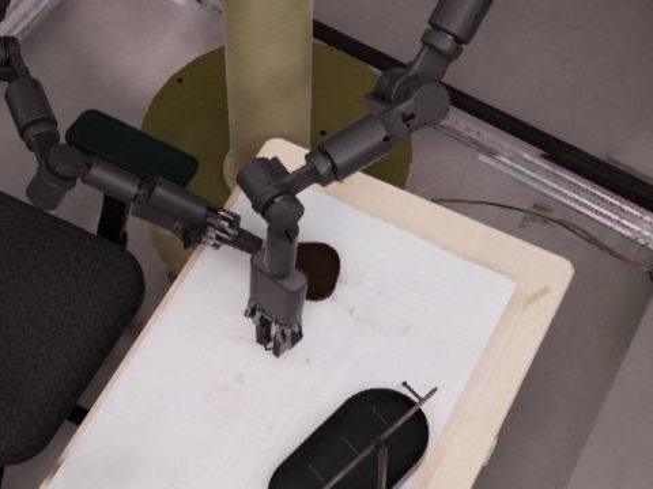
How far would I have to move to get from the spot at pixel (123, 237) to the black stand at (388, 440) in a straight line? (Unit: metres) Tell me briefly.
=> Somewhere around 0.77 m.
Compared to the black stand at (388, 440), how much farther from the lens is the spot at pixel (36, 285)? (Unit: metres) Answer in a sentence.
=> The gap is 0.37 m.
How far off is the spot at pixel (163, 258) from whoever took this picture? (Unit: metres) Answer in a sentence.
=> It's 2.88 m away.
